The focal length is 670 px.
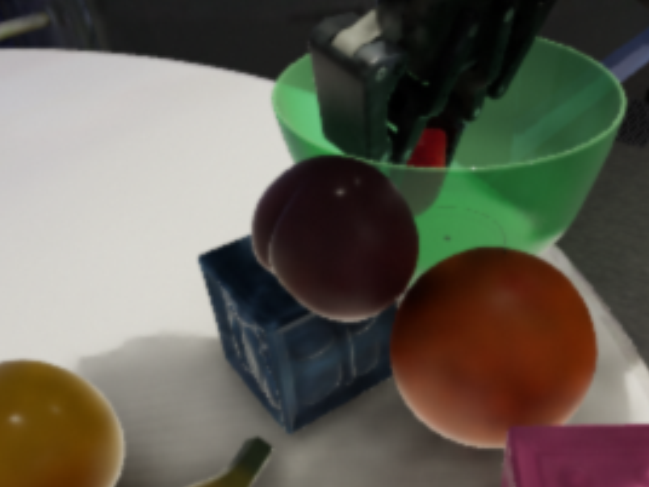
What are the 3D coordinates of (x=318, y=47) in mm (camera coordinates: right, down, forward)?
(1, -63, 241)

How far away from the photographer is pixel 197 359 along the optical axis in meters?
0.29

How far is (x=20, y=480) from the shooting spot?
0.20 m

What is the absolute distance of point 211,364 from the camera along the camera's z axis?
290 millimetres

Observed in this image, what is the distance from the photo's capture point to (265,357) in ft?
0.80

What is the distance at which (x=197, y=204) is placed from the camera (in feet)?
1.31

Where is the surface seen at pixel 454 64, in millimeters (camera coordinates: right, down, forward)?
(52, -66, 265)

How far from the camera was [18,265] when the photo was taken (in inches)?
14.38

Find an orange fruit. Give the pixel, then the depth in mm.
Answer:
(478, 369), 197 mm

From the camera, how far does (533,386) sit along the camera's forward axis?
0.641ft

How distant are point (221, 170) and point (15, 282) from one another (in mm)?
133

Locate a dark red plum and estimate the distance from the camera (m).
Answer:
[306, 216], 0.200 m

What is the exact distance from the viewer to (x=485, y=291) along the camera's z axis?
0.669ft
